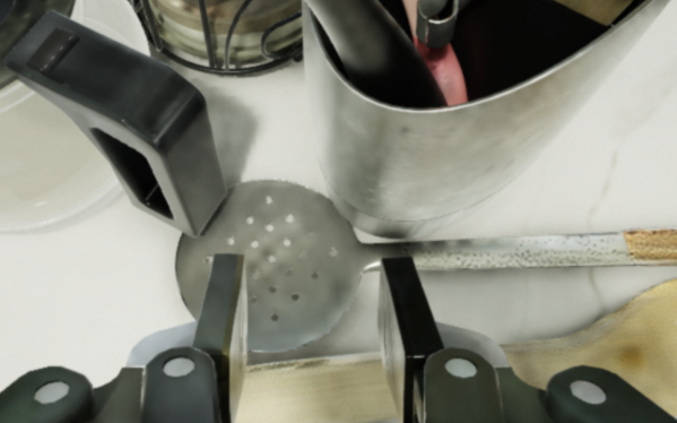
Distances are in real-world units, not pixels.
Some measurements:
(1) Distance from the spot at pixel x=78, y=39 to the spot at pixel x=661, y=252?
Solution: Around 26.3 cm, point to point.
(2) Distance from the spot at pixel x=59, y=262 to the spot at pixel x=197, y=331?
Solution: Around 19.6 cm, point to point.
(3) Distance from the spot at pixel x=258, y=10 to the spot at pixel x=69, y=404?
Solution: Around 24.1 cm, point to point.
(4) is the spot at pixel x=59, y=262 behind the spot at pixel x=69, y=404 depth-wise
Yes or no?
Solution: Yes.
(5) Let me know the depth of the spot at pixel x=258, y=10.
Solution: It's 29.6 cm away.
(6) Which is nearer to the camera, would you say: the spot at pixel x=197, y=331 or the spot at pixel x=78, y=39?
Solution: Looks like the spot at pixel x=197, y=331.
